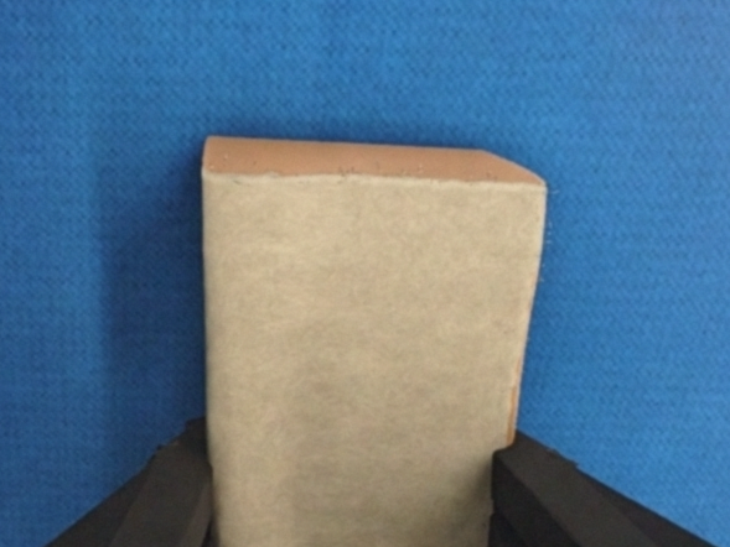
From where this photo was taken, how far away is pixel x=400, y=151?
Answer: It's about 5.3 in away.
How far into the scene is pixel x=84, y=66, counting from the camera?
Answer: It's about 5.0 in away.
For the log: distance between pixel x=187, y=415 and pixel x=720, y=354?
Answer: It comes to 4.9 in.
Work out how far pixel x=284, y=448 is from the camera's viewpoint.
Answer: Around 4.8 in.
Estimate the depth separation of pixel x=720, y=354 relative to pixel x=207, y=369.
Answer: Looks like 1.9 in.
